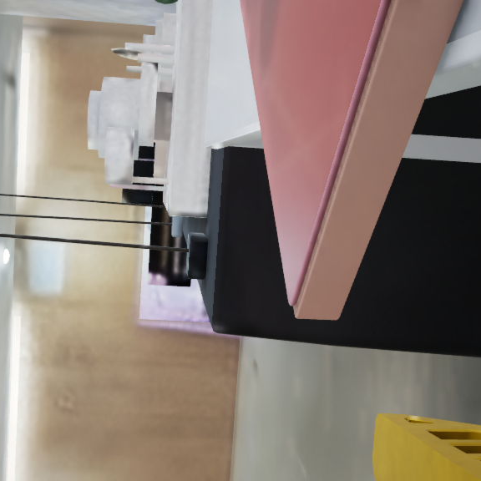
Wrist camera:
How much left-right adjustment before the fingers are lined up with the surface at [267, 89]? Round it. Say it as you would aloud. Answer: One inch to the right
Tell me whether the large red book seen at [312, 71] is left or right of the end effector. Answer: Right
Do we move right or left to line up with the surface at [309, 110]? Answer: Right
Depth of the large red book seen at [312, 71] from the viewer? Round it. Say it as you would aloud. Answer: Six inches
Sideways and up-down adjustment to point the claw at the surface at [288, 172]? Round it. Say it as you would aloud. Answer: One inch to the right, then two inches up
